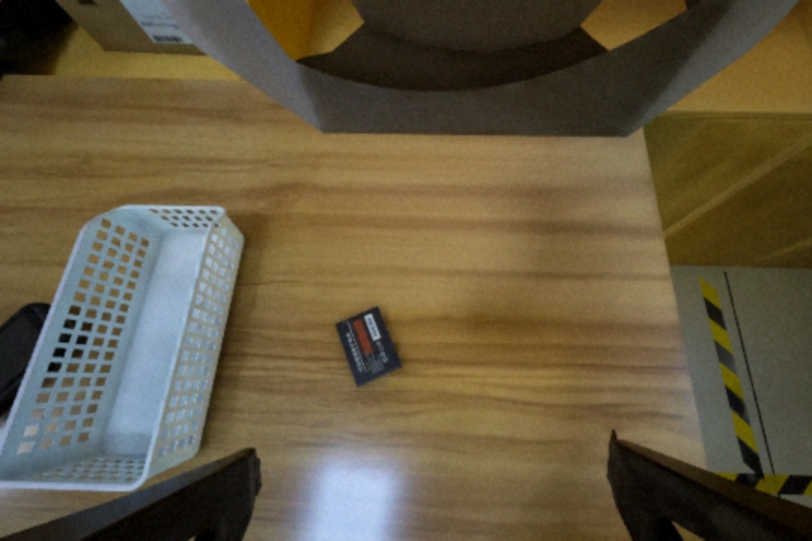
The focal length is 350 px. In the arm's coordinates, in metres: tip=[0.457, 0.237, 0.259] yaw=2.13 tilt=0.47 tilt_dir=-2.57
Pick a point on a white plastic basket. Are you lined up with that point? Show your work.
White plastic basket: at (170, 323)
Where the gripper would land: (436, 407)
Gap right in the picture ≈ -0.296 m
Gap up in the picture ≈ 0.087 m
Picture right, in the arm's axes = (cos(yaw), sin(yaw)) = (cos(2.13), sin(2.13)) = (-0.531, 0.848)
Picture up, in the arm's axes = (-sin(yaw), cos(yaw)) = (-0.848, -0.531)
Move = gap right × picture right + gap up × picture up = -0.296 × (-0.531, 0.848) + 0.087 × (-0.848, -0.531) = (0.083, -0.297) m
New position = tip + move = (0.457, 0.237) + (0.083, -0.297) = (0.540, -0.060) m
Length of the move = √(0.083² + (-0.297)²) = 0.308 m
Lined up (within 0.02 m)? 0.308 ≥ 0.02, so no
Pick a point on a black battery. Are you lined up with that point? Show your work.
Black battery: at (354, 332)
Where the gripper would land: (436, 407)
Gap right in the picture ≈ -0.088 m
Gap up in the picture ≈ 0.076 m
Picture right, in the arm's axes = (cos(yaw), sin(yaw)) = (cos(2.13), sin(2.13)) = (-0.531, 0.848)
Picture up, in the arm's axes = (-sin(yaw), cos(yaw)) = (-0.848, -0.531)
Move = gap right × picture right + gap up × picture up = -0.088 × (-0.531, 0.848) + 0.076 × (-0.848, -0.531) = (-0.018, -0.115) m
New position = tip + move = (0.457, 0.237) + (-0.018, -0.115) = (0.439, 0.122) m
Length of the move = √((-0.018)² + (-0.115)²) = 0.116 m
Lined up (within 0.02 m)? 0.116 ≥ 0.02, so no
